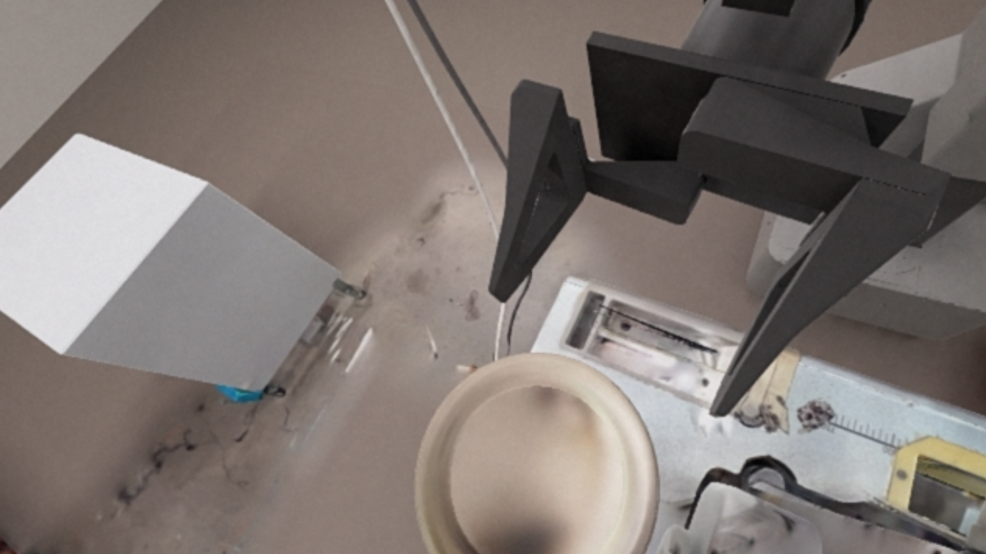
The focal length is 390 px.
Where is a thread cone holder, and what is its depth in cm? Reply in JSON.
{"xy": [518, 489], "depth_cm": 20.7}
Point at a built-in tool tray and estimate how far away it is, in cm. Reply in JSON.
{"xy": [685, 364], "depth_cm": 42.4}
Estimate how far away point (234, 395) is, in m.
1.227
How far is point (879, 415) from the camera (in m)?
0.362
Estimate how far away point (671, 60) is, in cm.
13.2
